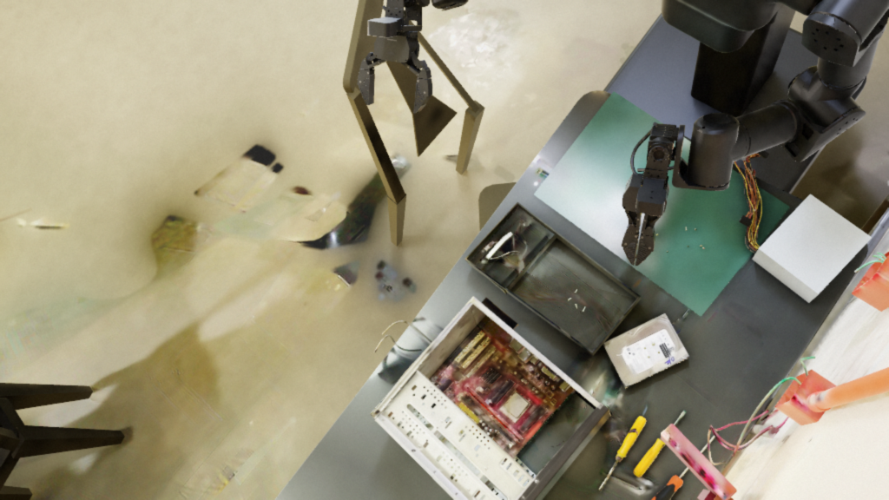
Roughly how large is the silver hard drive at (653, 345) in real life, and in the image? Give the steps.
Physical size ≈ 14.1 cm
Endpoints: (613, 365), (677, 335)
Size in the image = √((677 - 613)² + (365 - 335)²) = 71 px
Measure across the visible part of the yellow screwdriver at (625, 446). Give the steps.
Physical size ≈ 16.6 cm
Endpoints: (599, 490), (643, 417)
Size in the image = √((643 - 599)² + (490 - 417)²) = 85 px
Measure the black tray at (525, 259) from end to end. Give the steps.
Physical size ≈ 33.5 cm
Endpoints: (490, 231), (616, 327)
Size in the image = √((616 - 490)² + (327 - 231)²) = 158 px
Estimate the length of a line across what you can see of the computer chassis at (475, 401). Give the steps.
Physical size ≈ 34.4 cm
Endpoints: (422, 353), (559, 478)
Size in the image = √((559 - 422)² + (478 - 353)²) = 185 px
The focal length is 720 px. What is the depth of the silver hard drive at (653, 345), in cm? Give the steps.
Distance = focal length × physical size / size in the image = 720 × 14.1 / 71 = 143.0 cm
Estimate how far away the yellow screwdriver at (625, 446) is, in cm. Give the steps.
Distance = focal length × physical size / size in the image = 720 × 16.6 / 85 = 140.6 cm
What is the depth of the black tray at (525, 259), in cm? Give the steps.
Distance = focal length × physical size / size in the image = 720 × 33.5 / 158 = 152.7 cm
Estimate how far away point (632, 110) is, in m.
1.616
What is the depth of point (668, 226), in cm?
152.5
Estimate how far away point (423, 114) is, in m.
1.932
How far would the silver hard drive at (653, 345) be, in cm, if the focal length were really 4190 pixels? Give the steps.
Distance = focal length × physical size / size in the image = 4190 × 14.1 / 71 = 832.1 cm
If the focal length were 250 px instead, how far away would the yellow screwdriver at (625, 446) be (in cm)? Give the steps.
Distance = focal length × physical size / size in the image = 250 × 16.6 / 85 = 48.8 cm
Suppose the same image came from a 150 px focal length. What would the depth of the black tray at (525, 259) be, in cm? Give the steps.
Distance = focal length × physical size / size in the image = 150 × 33.5 / 158 = 31.8 cm
